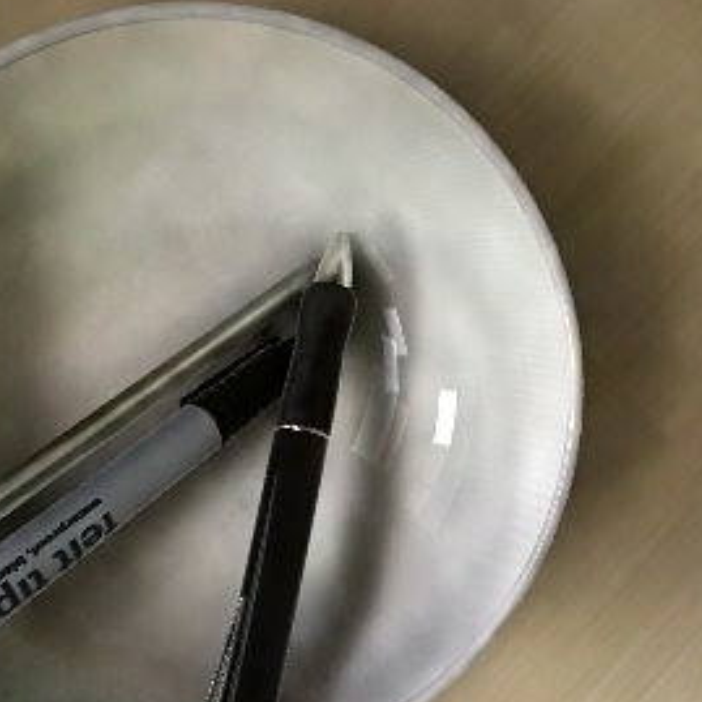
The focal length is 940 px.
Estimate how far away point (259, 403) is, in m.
0.20
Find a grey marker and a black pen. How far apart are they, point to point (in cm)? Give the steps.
Grey marker: at (24, 575), depth ≈ 16.7 cm
Black pen: at (293, 515), depth ≈ 18.3 cm
Gap across the image ≈ 4.7 cm
Depth gap = 18.3 - 16.7 = 1.6 cm
Total distance = sqrt(gap across the image^2 + depth gap^2) = sqrt(4.7^2 + 1.6^2) = 5.0 cm
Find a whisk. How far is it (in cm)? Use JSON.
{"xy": [32, 481], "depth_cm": 17.2}
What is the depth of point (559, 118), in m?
0.23
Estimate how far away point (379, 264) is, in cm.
21.1
